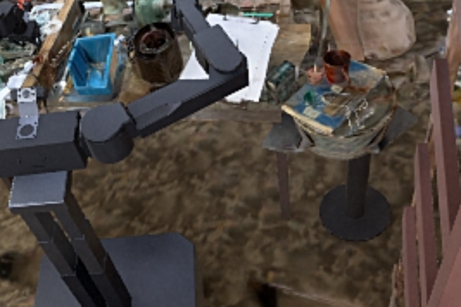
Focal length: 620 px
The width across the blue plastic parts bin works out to 0.6 feet.
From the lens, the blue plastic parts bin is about 7.4 feet away.
